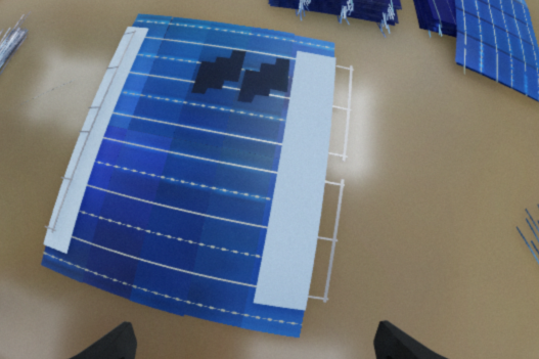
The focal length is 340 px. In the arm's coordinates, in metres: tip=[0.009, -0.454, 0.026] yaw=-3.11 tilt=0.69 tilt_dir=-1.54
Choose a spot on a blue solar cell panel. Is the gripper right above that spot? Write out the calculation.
Blue solar cell panel: at (210, 205)
Going straight down, the gripper lands at: (254, 321)
Gap right in the image ≈ -0.027 m
Gap up in the image ≈ 0.071 m
Image right, in the arm's axes = (cos(yaw), sin(yaw)) = (cos(-3.11), sin(-3.11)) = (-1.000, -0.032)
Image up, in the arm's axes = (-sin(yaw), cos(yaw)) = (0.032, -1.000)
Move = gap right × image right + gap up × image up = -0.027 × (-1.000, -0.032) + 0.071 × (0.032, -1.000) = (0.029, -0.070) m
New position = tip + move = (0.009, -0.454) + (0.029, -0.070) = (0.038, -0.524) m
Length of the move = √(0.029² + (-0.070)²) = 0.076 m
Lined up (within 0.02 m)? 0.076 ≥ 0.02, so no
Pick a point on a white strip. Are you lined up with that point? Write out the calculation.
White strip: at (299, 210)
Going straight down, the gripper lands at: (254, 321)
Gap right in the image ≈ 0.027 m
Gap up in the image ≈ 0.067 m
Image right, in the arm's axes = (cos(yaw), sin(yaw)) = (cos(-3.11), sin(-3.11)) = (-1.000, -0.032)
Image up, in the arm's axes = (-sin(yaw), cos(yaw)) = (0.032, -1.000)
Move = gap right × image right + gap up × image up = 0.027 × (-1.000, -0.032) + 0.067 × (0.032, -1.000) = (-0.025, -0.068) m
New position = tip + move = (0.009, -0.454) + (-0.025, -0.068) = (-0.016, -0.522) m
Length of the move = √((-0.025)² + (-0.068)²) = 0.072 m
Lined up (within 0.02 m)? 0.072 ≥ 0.02, so no
